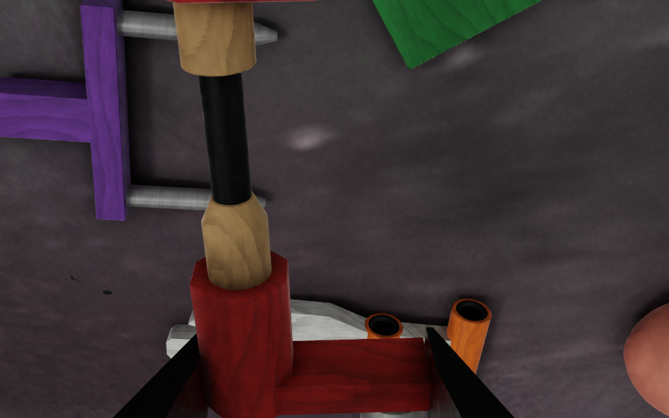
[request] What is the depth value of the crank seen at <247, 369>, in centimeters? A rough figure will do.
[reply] 13 centimeters
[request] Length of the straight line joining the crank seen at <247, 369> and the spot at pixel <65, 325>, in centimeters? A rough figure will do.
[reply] 15 centimeters
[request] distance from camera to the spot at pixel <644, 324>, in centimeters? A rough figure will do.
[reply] 24 centimeters
